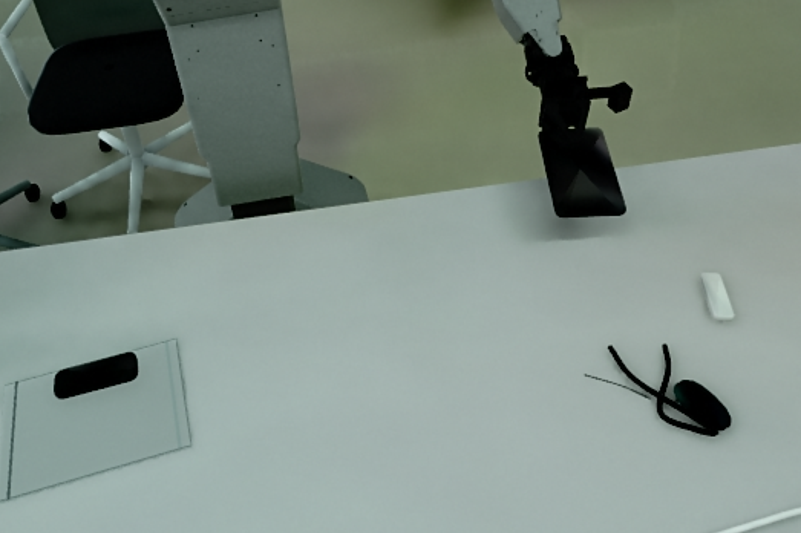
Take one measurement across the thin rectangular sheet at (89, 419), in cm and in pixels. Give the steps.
Physical size ~ 24.3 cm
Endpoints: (0, 444), (185, 393)
Size in the image = sqrt((185 - 0)**2 + (444 - 393)**2) = 192 px
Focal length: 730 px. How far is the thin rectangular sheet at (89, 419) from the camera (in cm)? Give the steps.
Depth = focal length * physical size / size in the image = 730 * 24.3 / 192 = 92.4 cm
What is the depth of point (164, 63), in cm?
219.8
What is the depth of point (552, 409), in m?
0.89
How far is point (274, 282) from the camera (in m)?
1.10
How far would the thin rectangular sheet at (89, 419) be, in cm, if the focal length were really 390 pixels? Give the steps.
Depth = focal length * physical size / size in the image = 390 * 24.3 / 192 = 49.4 cm
